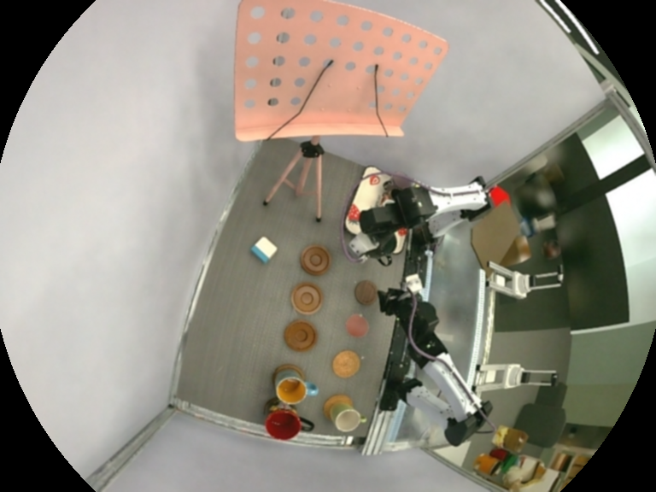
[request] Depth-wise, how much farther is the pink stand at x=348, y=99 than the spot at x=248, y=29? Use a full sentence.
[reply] The extra depth of the pink stand at x=348, y=99 over the spot at x=248, y=29 is 7.6 inches.
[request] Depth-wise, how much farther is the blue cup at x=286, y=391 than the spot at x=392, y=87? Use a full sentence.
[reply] The extra depth of the blue cup at x=286, y=391 over the spot at x=392, y=87 is 9.6 inches.
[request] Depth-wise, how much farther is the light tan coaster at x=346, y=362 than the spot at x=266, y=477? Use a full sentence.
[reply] The extra depth of the light tan coaster at x=346, y=362 over the spot at x=266, y=477 is 12.9 inches.
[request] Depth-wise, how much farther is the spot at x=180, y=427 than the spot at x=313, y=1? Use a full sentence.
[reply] The extra depth of the spot at x=180, y=427 over the spot at x=313, y=1 is 11.7 inches.
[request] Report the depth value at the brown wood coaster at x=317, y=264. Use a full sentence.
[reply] The distance between the lens and the brown wood coaster at x=317, y=264 is 31.7 inches.
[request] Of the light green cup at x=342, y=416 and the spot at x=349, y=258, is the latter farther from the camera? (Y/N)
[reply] N
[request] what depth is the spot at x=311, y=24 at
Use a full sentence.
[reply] The z-distance from the camera to the spot at x=311, y=24 is 9.2 inches.
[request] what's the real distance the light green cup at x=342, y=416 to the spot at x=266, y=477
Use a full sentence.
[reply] The light green cup at x=342, y=416 and the spot at x=266, y=477 sit about 13.5 inches from each other.
